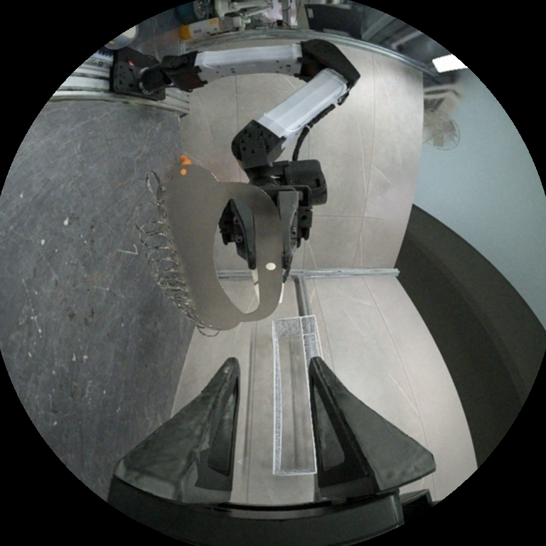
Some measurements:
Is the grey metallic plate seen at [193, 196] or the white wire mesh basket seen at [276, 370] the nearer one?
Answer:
the grey metallic plate
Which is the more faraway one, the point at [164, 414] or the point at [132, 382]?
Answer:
the point at [164, 414]
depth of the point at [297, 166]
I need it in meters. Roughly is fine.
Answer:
0.25 m
